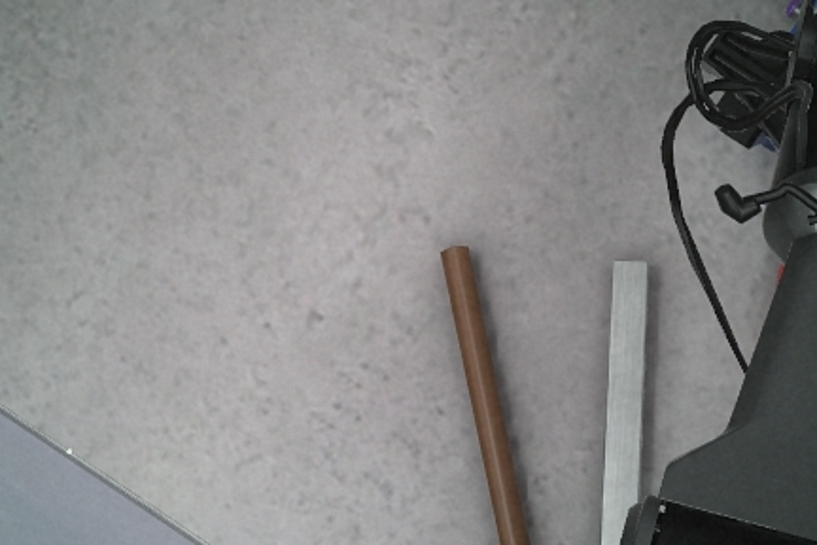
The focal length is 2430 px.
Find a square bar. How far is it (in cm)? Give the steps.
Pixel: (623, 489)
Endpoints: (605, 401), (642, 403)
Span in pixels = √((642 − 605)² + (403 − 401)²) = 37 px
Physical span ≈ 1.8 cm
Depth = focal length × physical span / span in pixels = 2430 × 1.8 / 37 = 118.2 cm
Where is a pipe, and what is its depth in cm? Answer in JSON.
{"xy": [481, 360], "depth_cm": 116.7}
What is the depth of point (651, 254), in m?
1.194
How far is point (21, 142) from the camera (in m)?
1.231
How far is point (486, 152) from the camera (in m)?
1.215
